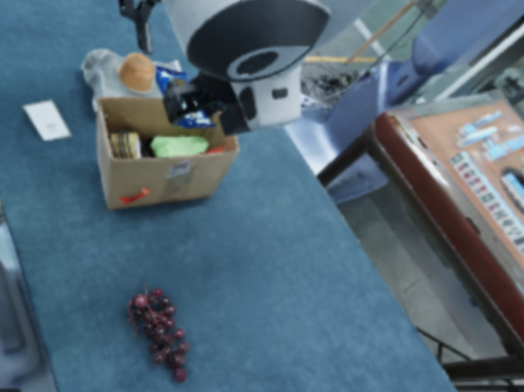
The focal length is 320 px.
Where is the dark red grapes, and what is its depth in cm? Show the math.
Position in the image: (172, 358)
Endpoints: (144, 296), (183, 381)
Size in pixels = √((183 - 144)² + (381 - 296)²) = 94 px
True size ≈ 15.2 cm
Distance from the camera = focal length · true size / size in pixels = 320 · 15.2 / 94 = 51.7 cm
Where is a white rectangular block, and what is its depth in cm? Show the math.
Position in the image: (52, 124)
Endpoints: (37, 102), (57, 138)
Size in pixels = √((57 - 37)² + (138 - 102)²) = 41 px
True size ≈ 8.1 cm
Distance from the camera = focal length · true size / size in pixels = 320 · 8.1 / 41 = 63.2 cm
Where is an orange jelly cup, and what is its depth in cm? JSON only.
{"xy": [134, 69], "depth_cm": 66.8}
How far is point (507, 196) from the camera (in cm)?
117.3
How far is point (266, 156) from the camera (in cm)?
82.9
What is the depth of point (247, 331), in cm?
60.5
